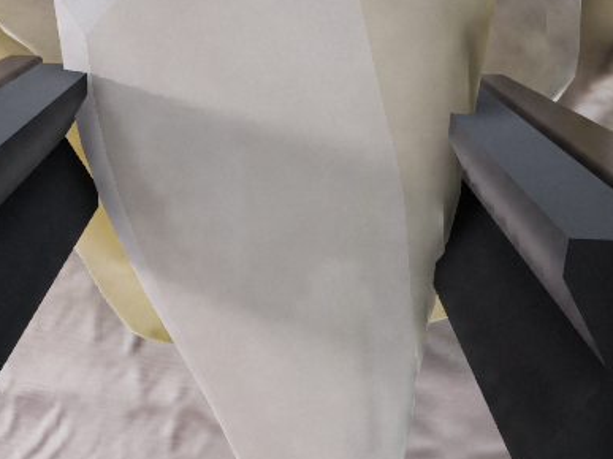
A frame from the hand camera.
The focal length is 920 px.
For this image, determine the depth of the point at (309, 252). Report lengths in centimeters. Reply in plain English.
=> In this image, the depth of the point at (309, 252) is roughly 11.1 cm.
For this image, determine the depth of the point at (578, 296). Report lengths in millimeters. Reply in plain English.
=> From where the picture was taken, the point at (578, 296) is about 64 mm away.
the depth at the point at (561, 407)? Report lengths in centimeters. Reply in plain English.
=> Along the camera's viewing axis, the point at (561, 407) is 6.9 cm out.
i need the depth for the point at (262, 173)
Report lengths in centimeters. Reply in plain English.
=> The range from the camera to the point at (262, 173) is 11.1 cm.
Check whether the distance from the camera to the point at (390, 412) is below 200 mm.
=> yes
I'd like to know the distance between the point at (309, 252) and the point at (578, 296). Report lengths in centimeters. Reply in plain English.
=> A straight line from the point at (309, 252) to the point at (578, 296) would be 5.0 cm long.
